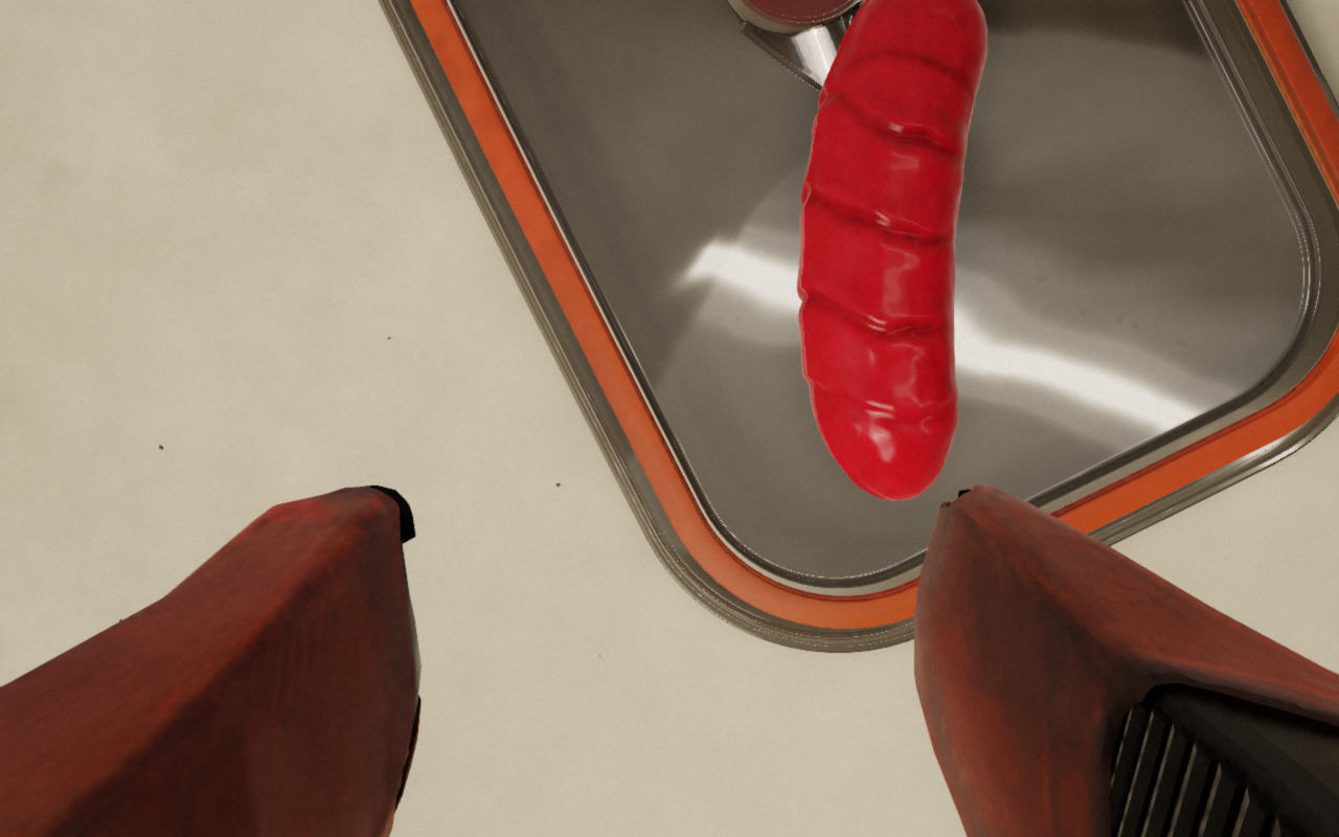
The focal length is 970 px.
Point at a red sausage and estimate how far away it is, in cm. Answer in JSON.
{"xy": [899, 70], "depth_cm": 16.6}
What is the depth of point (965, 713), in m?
0.076
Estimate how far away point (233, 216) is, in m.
0.199
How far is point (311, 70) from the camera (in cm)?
19.9
